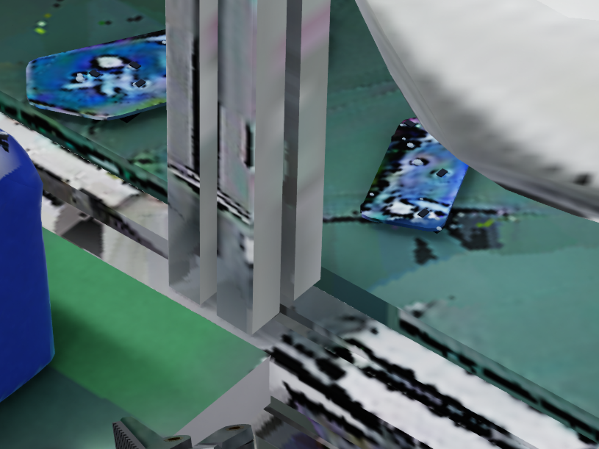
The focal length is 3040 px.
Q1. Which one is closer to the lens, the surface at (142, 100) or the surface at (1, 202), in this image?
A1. surface at (1, 202)

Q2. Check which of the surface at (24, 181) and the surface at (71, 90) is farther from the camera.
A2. surface at (71, 90)

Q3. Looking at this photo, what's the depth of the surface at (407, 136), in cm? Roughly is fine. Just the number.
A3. 116

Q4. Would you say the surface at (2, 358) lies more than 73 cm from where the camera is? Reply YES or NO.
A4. YES

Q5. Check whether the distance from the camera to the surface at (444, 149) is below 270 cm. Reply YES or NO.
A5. YES

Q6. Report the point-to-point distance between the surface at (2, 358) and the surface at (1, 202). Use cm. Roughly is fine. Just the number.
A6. 6

